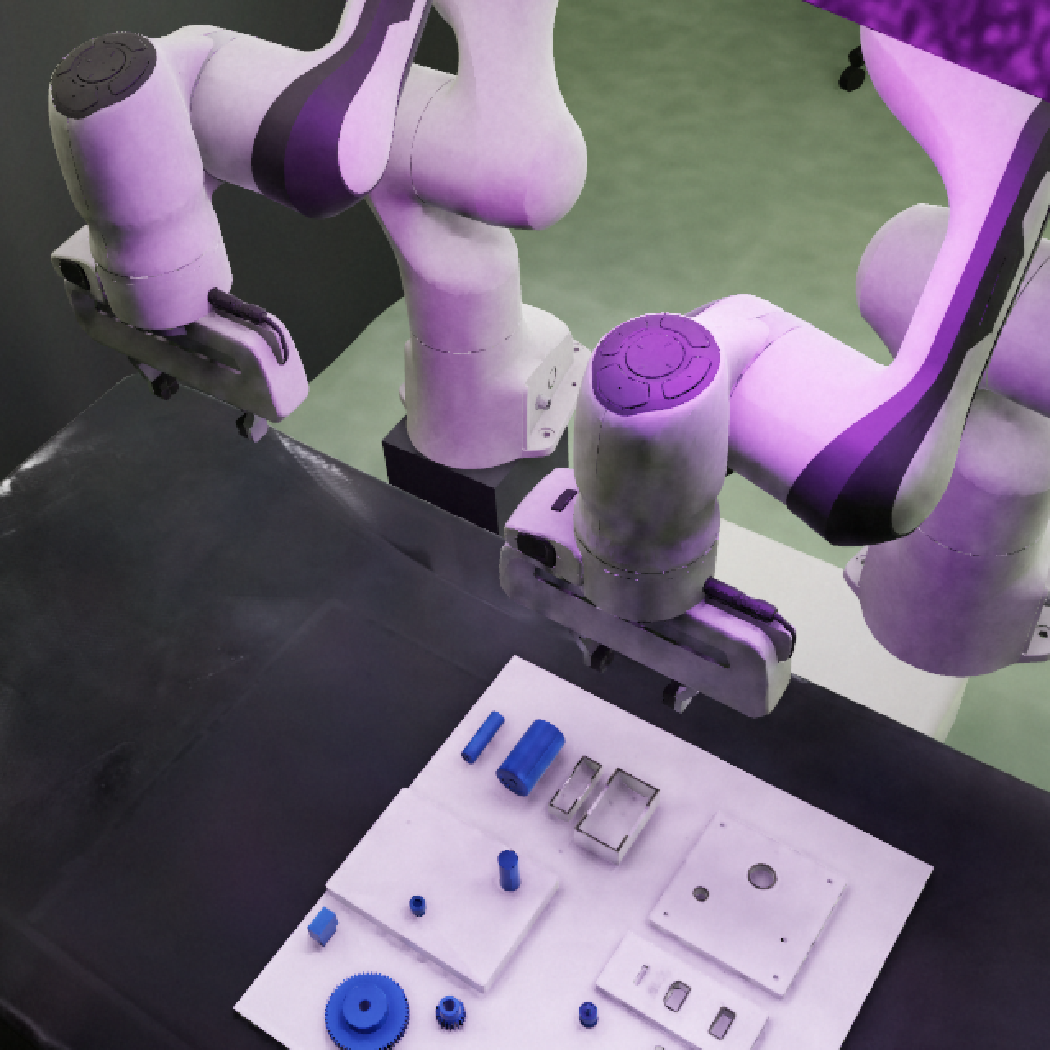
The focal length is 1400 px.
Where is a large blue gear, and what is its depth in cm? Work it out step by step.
Pixel: (360, 999)
Opposite edges: (325, 1010), (410, 1010)
Size in pixels = 410 - 325 = 85 px
Real size ~ 6.3 cm
Depth = focal length * real size / size in pixels = 1400 * 6.3 / 85 = 103.8 cm
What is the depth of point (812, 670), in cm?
181.8
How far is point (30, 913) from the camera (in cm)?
112.2
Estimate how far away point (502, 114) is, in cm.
112.5
